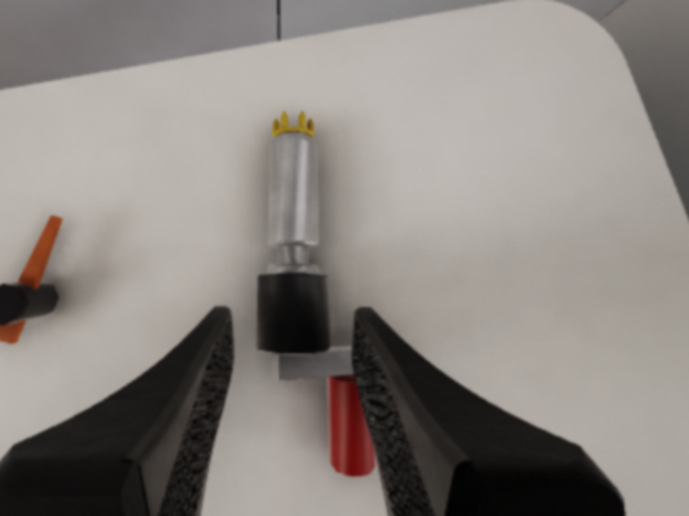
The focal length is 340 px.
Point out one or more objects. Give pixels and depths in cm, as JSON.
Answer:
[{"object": "orange-handled black cylinder", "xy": [10, 312], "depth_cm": 10.4}]

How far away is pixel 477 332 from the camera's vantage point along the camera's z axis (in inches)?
6.47

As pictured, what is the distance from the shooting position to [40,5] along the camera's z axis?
177mm

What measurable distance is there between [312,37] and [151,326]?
0.503ft

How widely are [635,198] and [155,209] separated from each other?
221mm

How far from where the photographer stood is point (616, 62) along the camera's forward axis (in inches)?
7.19

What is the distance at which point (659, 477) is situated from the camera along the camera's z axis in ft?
0.588

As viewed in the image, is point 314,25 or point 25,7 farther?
point 314,25

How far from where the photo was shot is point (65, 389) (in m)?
0.128

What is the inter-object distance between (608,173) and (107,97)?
0.783 feet

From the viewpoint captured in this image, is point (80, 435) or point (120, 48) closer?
point (80, 435)

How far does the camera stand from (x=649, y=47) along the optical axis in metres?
0.434

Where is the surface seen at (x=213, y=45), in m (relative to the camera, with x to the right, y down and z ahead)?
(-0.126, -0.201, 0.269)

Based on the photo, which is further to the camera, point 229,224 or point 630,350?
point 630,350

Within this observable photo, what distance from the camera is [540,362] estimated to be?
170 millimetres

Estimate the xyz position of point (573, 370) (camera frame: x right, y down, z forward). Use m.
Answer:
(0.092, 0.044, 0.173)

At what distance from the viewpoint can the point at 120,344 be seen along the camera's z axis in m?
0.132

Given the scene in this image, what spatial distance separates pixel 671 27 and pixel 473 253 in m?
0.459
